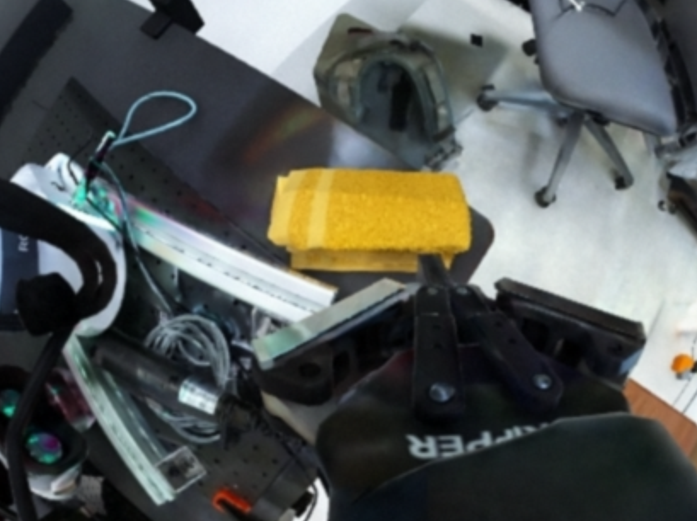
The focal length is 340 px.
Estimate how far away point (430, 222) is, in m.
0.29
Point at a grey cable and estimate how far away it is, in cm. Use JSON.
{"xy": [222, 368], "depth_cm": 27.4}
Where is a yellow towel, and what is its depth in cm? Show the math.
Pixel: (384, 220)
Endpoints: (271, 218), (470, 222)
Span in the image = √((470 - 271)² + (222 - 218)²) = 199 px
Real span ≈ 17.0 cm
Distance from the camera = focal length · real span / span in the image = 340 · 17.0 / 199 = 29.0 cm
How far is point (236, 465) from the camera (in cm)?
28.2
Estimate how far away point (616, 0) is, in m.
0.61
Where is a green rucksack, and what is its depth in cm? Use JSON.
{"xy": [418, 106], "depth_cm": 72.6}
